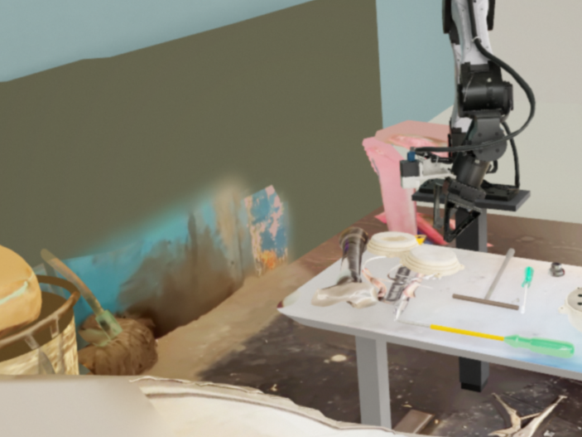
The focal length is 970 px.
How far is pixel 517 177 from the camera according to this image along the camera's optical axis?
1958 mm

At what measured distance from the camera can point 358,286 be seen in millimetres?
1573

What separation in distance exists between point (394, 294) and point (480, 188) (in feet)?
0.772

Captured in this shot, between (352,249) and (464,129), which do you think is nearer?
(352,249)

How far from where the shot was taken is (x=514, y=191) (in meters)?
1.956

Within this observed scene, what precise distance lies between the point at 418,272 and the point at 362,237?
15.8 cm

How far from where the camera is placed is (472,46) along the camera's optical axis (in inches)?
64.91

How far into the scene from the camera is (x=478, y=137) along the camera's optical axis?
1.544 m

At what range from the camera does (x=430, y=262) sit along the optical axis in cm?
165.8

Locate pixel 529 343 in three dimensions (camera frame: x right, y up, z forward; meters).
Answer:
(0.344, -0.181, 1.395)

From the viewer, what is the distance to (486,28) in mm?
1674

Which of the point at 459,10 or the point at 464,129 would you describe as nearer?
the point at 459,10

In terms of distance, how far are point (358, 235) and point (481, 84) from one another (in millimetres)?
364

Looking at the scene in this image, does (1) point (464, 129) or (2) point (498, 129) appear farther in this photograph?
(1) point (464, 129)

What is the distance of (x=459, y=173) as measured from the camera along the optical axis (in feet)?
5.359

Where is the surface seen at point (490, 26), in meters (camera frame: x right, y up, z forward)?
(0.369, 0.354, 1.794)

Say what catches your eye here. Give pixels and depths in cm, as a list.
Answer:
- yellow shafted screwdriver (553,349): 137.4 cm
- round grey dial plate (581,302): 143.8 cm
- pink handled pliers (408,289): 161.3 cm

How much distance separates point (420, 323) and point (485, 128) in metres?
0.329
